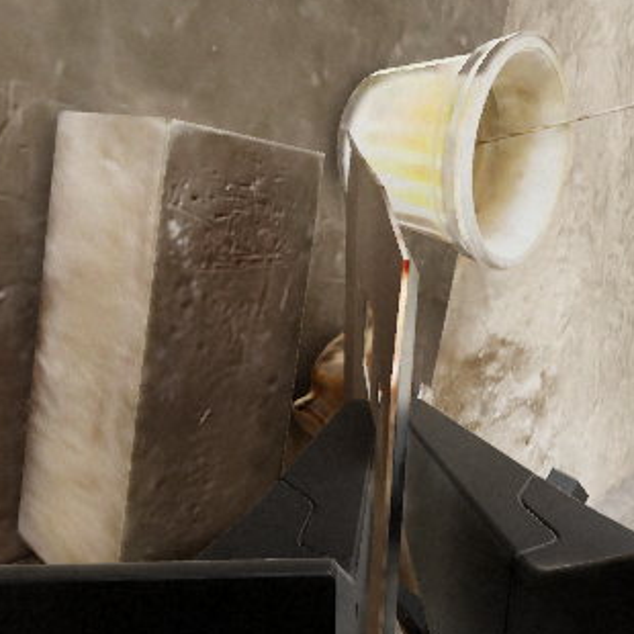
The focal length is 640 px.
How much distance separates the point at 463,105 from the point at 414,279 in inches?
8.07

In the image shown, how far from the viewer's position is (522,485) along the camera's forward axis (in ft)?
0.241

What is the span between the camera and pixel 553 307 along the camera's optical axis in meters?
0.715

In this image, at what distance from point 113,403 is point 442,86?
19.0 cm

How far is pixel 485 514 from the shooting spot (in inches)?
2.64

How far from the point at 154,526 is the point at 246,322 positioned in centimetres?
7.1

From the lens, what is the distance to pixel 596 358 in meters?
0.868

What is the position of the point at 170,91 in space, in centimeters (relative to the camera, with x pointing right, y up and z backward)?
(-5.6, 8.9, -25.0)

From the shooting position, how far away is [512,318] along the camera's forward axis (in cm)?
63.4

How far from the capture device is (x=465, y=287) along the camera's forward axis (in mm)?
546

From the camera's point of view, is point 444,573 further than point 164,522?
No

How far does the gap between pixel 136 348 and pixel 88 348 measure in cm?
2.6

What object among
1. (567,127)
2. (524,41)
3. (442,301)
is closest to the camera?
(524,41)

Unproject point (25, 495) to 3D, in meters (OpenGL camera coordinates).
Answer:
(-0.104, -0.064, -0.243)

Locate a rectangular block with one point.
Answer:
[156, 477]

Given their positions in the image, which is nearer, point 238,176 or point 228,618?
point 228,618

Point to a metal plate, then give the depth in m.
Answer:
(389, 266), 0.111 m

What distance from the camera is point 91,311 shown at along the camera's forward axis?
210mm

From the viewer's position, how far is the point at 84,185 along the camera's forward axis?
0.211 meters
